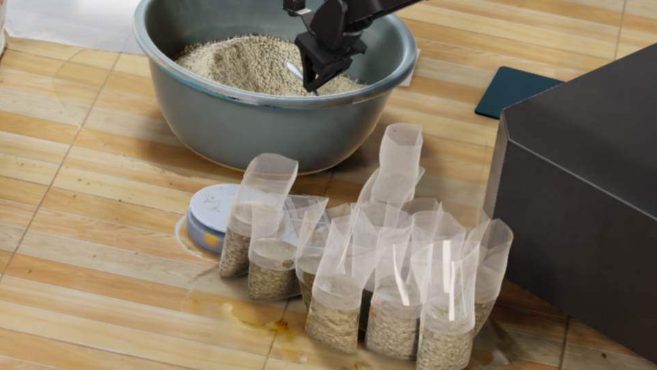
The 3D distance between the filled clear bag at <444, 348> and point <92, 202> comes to 0.6 meters.
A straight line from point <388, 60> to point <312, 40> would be 0.2 meters long.
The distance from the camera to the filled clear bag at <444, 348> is 3.8 meters.
